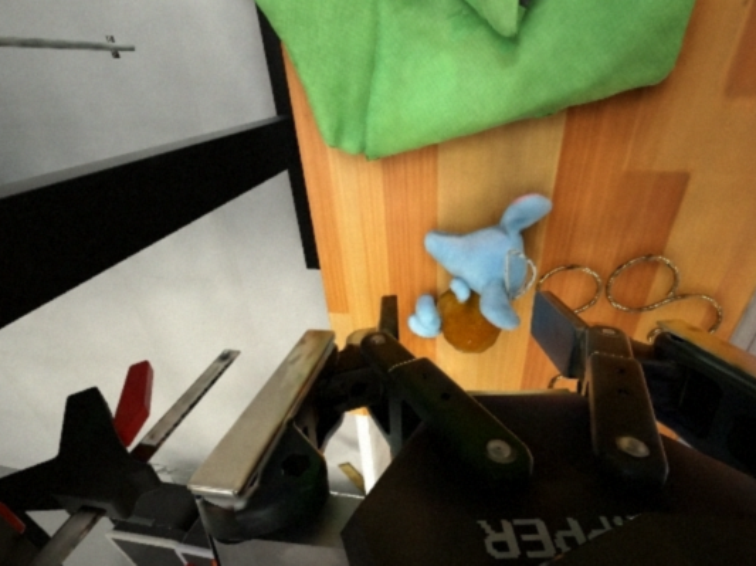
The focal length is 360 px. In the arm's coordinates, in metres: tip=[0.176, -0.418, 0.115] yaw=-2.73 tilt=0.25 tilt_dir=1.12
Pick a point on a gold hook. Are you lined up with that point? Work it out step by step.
Gold hook: at (575, 267)
Where the gripper would land: (463, 276)
Gap right in the picture: about 0.061 m
Gap up in the picture: about -0.001 m
Picture right, in the arm's axes = (cos(yaw), sin(yaw)) = (cos(-2.73), sin(-2.73)) = (-0.916, -0.400)
Picture up, in the arm's axes = (-sin(yaw), cos(yaw)) = (0.400, -0.916)
Move = gap right * picture right + gap up * picture up = 0.061 * (-0.916, -0.400) + (-0.001) * (0.400, -0.916) = (-0.056, -0.023) m
New position = tip + move = (0.176, -0.418) + (-0.056, -0.023) = (0.120, -0.441) m
Distance to move = sqrt((-0.056)^2 + (-0.023)^2) = 0.061 m
Lined up (within 0.02 m)? 0.061 >= 0.02, so no
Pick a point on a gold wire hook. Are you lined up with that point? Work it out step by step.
Gold wire hook: at (716, 304)
Where the gripper would land: (463, 276)
Gap right in the picture: about 0.137 m
Gap up in the picture: about -0.018 m
Picture right, in the arm's axes = (cos(yaw), sin(yaw)) = (cos(-2.73), sin(-2.73)) = (-0.916, -0.400)
Picture up, in the arm's axes = (-sin(yaw), cos(yaw)) = (0.400, -0.916)
Move = gap right * picture right + gap up * picture up = 0.137 * (-0.916, -0.400) + (-0.018) * (0.400, -0.916) = (-0.133, -0.038) m
New position = tip + move = (0.176, -0.418) + (-0.133, -0.038) = (0.043, -0.456) m
Distance to move = sqrt((-0.133)^2 + (-0.038)^2) = 0.138 m
Lined up (within 0.02 m)? 0.138 >= 0.02, so no
